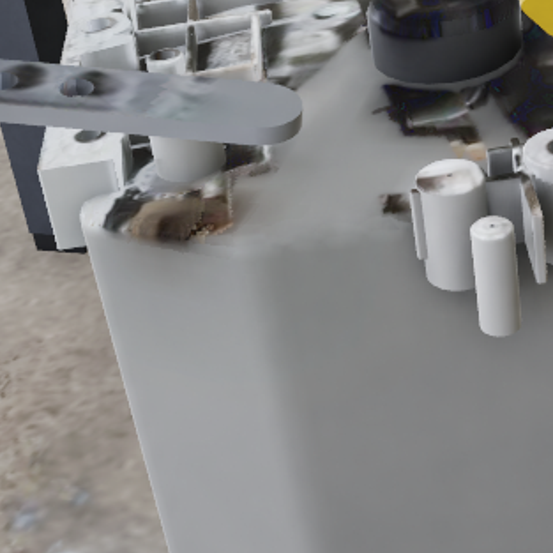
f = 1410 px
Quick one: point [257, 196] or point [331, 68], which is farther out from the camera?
point [331, 68]

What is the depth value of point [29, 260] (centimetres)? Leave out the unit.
96.0

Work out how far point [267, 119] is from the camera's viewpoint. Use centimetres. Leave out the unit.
38.2

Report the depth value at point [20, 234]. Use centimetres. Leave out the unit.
99.3

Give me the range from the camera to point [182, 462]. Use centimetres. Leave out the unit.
58.2

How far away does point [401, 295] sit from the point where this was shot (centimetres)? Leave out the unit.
50.8

